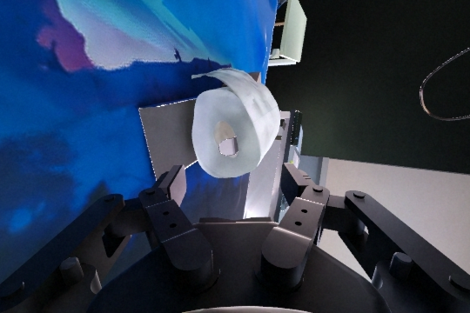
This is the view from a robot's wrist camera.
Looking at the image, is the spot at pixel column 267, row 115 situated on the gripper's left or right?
right
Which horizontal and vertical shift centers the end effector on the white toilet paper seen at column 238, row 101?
right 0.6 centimetres, up 4.6 centimetres
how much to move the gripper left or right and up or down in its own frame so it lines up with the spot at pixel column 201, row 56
left 4.4 centimetres, up 10.2 centimetres
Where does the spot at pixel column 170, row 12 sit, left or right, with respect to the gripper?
left
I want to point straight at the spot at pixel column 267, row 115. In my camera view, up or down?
up
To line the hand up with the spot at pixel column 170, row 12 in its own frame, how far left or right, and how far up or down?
left 7.0 centimetres, up 14.0 centimetres
